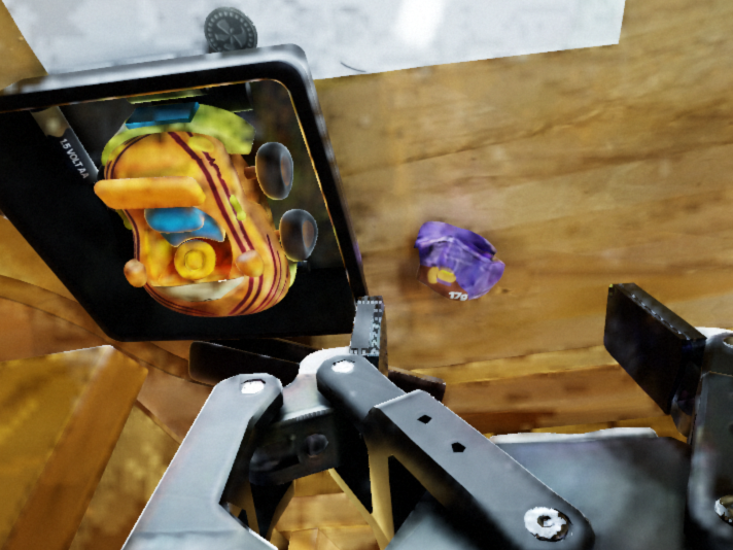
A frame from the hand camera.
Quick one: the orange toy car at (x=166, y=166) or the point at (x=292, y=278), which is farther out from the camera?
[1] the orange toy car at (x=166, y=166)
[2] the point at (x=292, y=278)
[2]

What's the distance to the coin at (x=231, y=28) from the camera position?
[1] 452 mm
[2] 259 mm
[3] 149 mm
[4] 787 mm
[2]

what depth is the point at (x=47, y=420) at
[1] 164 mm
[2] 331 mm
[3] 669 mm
[1]

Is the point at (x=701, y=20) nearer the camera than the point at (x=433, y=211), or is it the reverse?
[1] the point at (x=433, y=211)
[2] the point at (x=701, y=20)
[2]

